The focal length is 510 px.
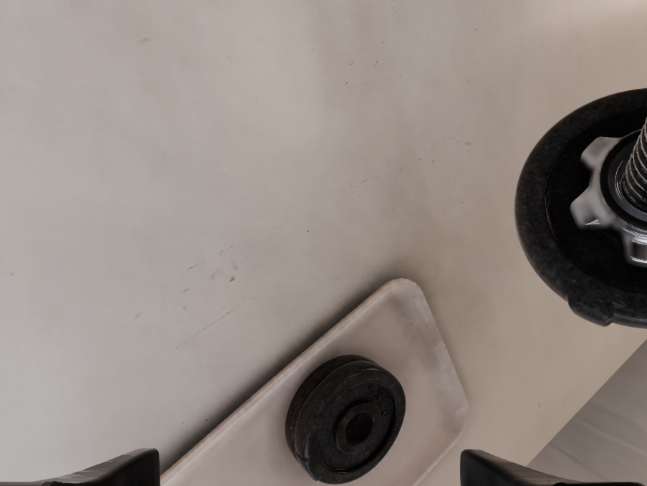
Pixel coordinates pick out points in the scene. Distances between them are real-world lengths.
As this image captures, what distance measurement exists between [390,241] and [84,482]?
0.30m

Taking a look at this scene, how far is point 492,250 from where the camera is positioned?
0.47 meters

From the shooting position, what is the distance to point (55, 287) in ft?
0.90

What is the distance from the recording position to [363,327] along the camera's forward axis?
395 millimetres

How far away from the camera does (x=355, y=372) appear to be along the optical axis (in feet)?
1.18

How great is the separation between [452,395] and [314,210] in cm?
23.1

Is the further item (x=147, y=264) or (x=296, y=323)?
(x=296, y=323)

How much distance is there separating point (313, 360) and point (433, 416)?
159 millimetres

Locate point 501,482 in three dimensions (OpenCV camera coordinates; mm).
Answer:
(47, 64, 138)

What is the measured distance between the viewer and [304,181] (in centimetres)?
34.3

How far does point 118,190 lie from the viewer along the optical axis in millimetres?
280

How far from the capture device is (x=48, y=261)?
0.27 meters

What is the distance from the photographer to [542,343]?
544 mm

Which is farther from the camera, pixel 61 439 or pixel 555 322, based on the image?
pixel 555 322

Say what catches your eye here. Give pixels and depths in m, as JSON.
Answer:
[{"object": "black plate", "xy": [324, 431], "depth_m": 0.361}, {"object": "silver star nut", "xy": [608, 214], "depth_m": 0.178}]

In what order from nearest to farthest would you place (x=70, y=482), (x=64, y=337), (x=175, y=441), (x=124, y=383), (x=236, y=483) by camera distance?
(x=70, y=482) → (x=64, y=337) → (x=124, y=383) → (x=175, y=441) → (x=236, y=483)

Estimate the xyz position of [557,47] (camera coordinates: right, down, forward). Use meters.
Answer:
(0.205, -0.171, 0.451)

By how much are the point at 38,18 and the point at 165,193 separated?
104 millimetres
